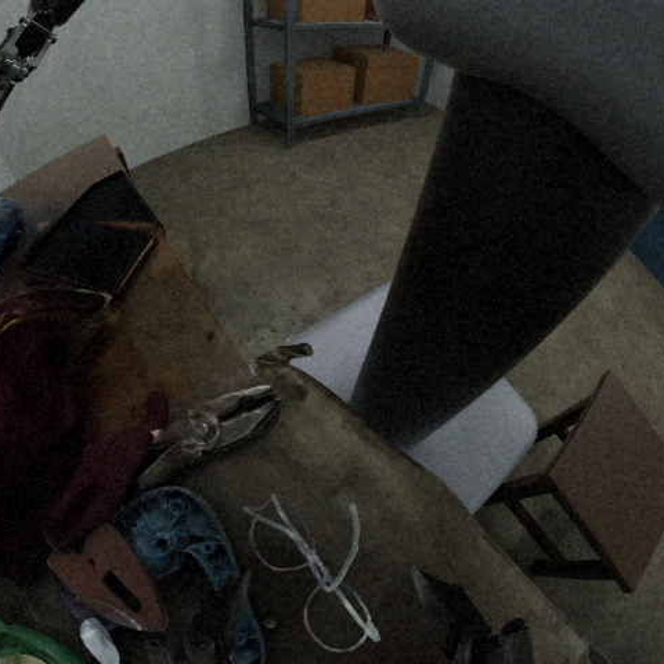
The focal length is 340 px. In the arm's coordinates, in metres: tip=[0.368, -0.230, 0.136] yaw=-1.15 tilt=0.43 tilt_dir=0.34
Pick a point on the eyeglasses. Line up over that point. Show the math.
Eyeglasses: pixel (281, 534)
Where the gripper would land: (320, 552)
Error right in the picture ≈ -0.030 m
Error up in the picture ≈ 0.014 m
Picture right, in the arm's axes = (cos(yaw), sin(yaw)) = (cos(-1.15), sin(-1.15)) = (0.408, -0.913)
Picture up, in the arm's axes = (-sin(yaw), cos(yaw)) = (0.913, 0.408)
Move = error right × picture right + error up × picture up = -0.030 × (0.408, -0.913) + 0.014 × (0.913, 0.408) = (0.001, 0.033) m
Target = tip + move = (0.368, -0.230) + (0.001, 0.033) = (0.369, -0.197) m
Distance to move = √(0.001² + 0.033²) = 0.033 m
Lined up before moving (within 0.02 m)? 0.033 ≥ 0.02, so no
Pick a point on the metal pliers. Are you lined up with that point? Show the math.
Metal pliers: pixel (202, 432)
Where the gripper would land: (320, 552)
Error right in the picture ≈ -0.092 m
Error up in the picture ≈ 0.091 m
Picture right, in the arm's axes = (cos(yaw), sin(yaw)) = (cos(-1.15), sin(-1.15)) = (0.408, -0.913)
Picture up, in the arm's axes = (-sin(yaw), cos(yaw)) = (0.913, 0.408)
Move = error right × picture right + error up × picture up = -0.092 × (0.408, -0.913) + 0.091 × (0.913, 0.408) = (0.046, 0.121) m
Target = tip + move = (0.368, -0.230) + (0.046, 0.121) = (0.414, -0.109) m
Distance to move = √(0.046² + 0.121²) = 0.129 m
Lined up (within 0.02 m)? 0.129 ≥ 0.02, so no
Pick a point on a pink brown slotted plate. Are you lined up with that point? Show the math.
Pink brown slotted plate: pixel (121, 560)
Where the gripper would land: (320, 552)
Error right in the picture ≈ -0.146 m
Error up in the picture ≈ -0.020 m
Picture right, in the arm's axes = (cos(yaw), sin(yaw)) = (cos(-1.15), sin(-1.15)) = (0.408, -0.913)
Picture up, in the arm's axes = (-sin(yaw), cos(yaw)) = (0.913, 0.408)
Move = error right × picture right + error up × picture up = -0.146 × (0.408, -0.913) + (-0.020) × (0.913, 0.408) = (-0.078, 0.125) m
Target = tip + move = (0.368, -0.230) + (-0.078, 0.125) = (0.290, -0.105) m
Distance to move = √((-0.078)² + 0.125²) = 0.147 m
Lined up (within 0.02 m)? 0.147 ≥ 0.02, so no
